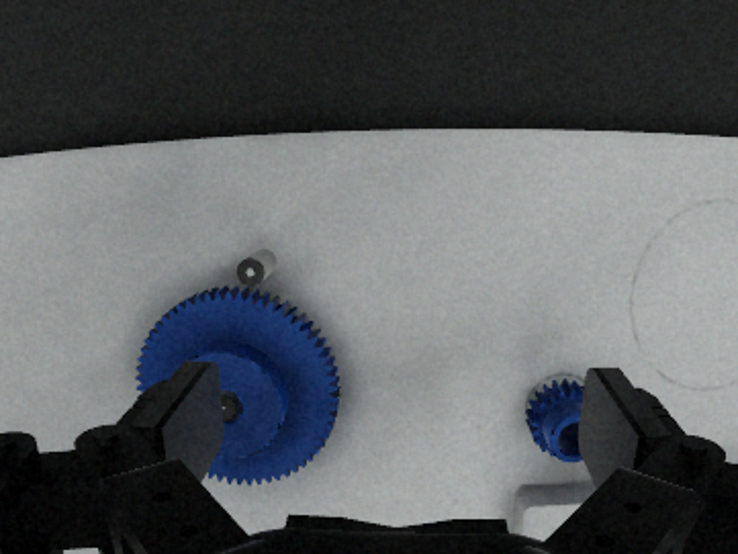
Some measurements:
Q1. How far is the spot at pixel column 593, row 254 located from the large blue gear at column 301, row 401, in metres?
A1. 0.097 m

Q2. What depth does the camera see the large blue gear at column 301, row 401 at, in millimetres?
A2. 187 mm

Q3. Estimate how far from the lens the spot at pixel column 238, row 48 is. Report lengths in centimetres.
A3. 18.4 cm

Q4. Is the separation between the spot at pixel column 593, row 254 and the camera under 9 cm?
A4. No

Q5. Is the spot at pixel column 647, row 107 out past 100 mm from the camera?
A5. Yes

